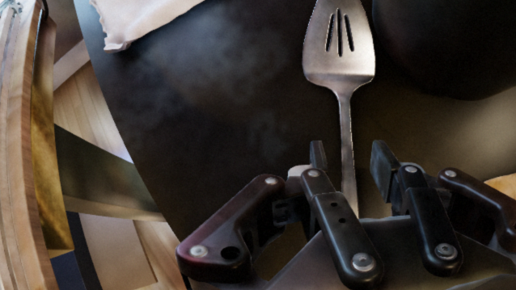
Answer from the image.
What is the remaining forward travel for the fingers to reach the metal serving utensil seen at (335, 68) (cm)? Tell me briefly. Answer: 7.8 cm in the pointing direction.
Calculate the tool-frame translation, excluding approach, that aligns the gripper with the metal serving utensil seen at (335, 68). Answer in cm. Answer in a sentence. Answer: Aligning the claw with the metal serving utensil seen at (335, 68) in the tool frame takes 0.2 cm right and 4.0 cm up.
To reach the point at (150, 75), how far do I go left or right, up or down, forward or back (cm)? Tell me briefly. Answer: Roughly 16.4 cm left, 3.5 cm up and 8.1 cm forward.
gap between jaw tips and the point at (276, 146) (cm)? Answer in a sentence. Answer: That's about 6.2 cm.
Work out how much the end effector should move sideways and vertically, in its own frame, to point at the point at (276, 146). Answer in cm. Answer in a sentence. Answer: In the gripper's own frame, pointing the fingers straight at the point at (276, 146) calls for a shift of 4.6 cm left and 1.3 cm down.
